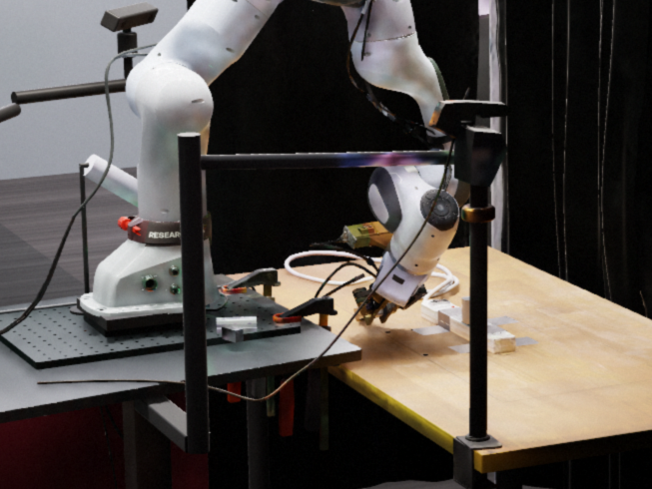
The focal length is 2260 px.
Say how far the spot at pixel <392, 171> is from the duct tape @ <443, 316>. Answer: The real-world distance between the spot at pixel <392, 171> and the duct tape @ <443, 316> is approximately 0.34m.
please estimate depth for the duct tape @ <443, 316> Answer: The duct tape @ <443, 316> sits 3.93m from the camera.
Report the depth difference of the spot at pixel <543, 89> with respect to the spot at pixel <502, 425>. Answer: Compared with the spot at pixel <502, 425>, the spot at pixel <543, 89> is farther from the lens by 1.03m.
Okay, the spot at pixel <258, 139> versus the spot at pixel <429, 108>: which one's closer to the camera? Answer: Between the spot at pixel <258, 139> and the spot at pixel <429, 108>, the one closer to the camera is the spot at pixel <429, 108>.
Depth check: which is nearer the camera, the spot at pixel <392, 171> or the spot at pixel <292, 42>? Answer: In this photo, of the spot at pixel <392, 171> and the spot at pixel <292, 42>, the one closer to the camera is the spot at pixel <392, 171>.
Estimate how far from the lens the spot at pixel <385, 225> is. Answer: The spot at pixel <385, 225> appears at a camera distance of 3.71m.
